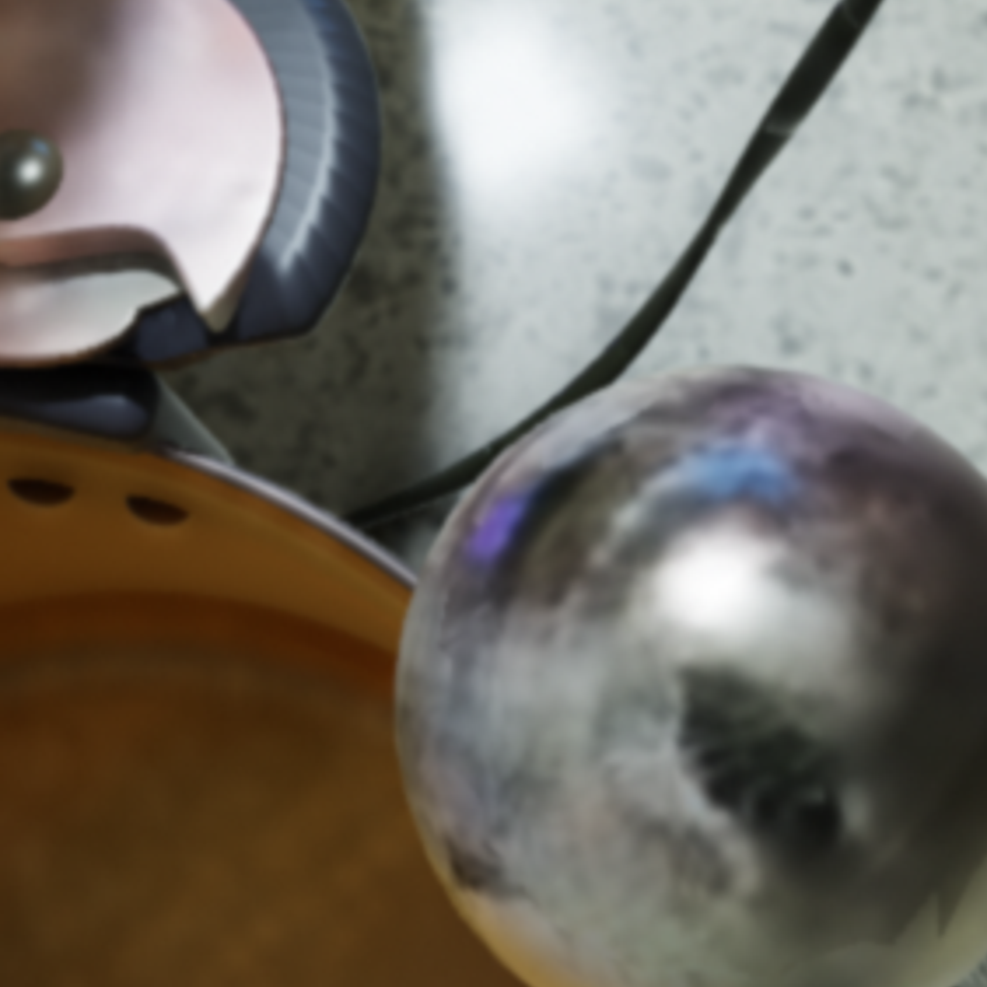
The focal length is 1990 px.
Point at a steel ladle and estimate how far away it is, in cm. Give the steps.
Pixel: (764, 817)
Opposite edges: (673, 367), (954, 986)
Apparent size = sqrt((954 - 673)**2 + (986 - 367)**2) = 680 px
Actual size ~ 5.3 cm
Distance from the camera = focal length * actual size / apparent size = 1990 * 5.3 / 680 = 15.5 cm
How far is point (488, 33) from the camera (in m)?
0.403
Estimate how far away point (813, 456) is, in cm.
15.6
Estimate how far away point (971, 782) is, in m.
0.148
